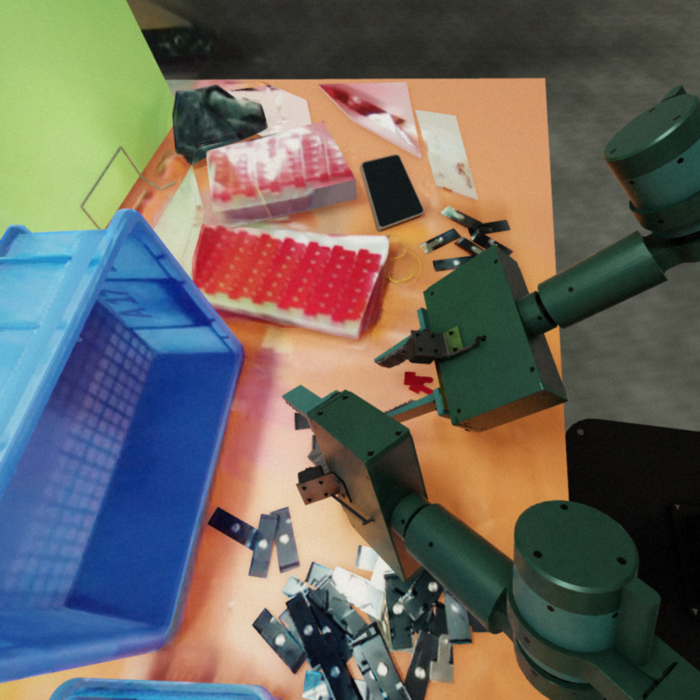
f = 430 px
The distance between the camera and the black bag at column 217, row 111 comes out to 31.5 inches.
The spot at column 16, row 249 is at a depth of 15.2 inches.
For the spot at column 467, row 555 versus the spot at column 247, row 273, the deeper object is the spot at column 247, row 273.
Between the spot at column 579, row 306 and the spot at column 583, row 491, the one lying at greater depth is the spot at column 583, row 491.
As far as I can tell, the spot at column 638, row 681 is 7.5 inches from the camera.
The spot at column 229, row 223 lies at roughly 27.5 inches from the camera.
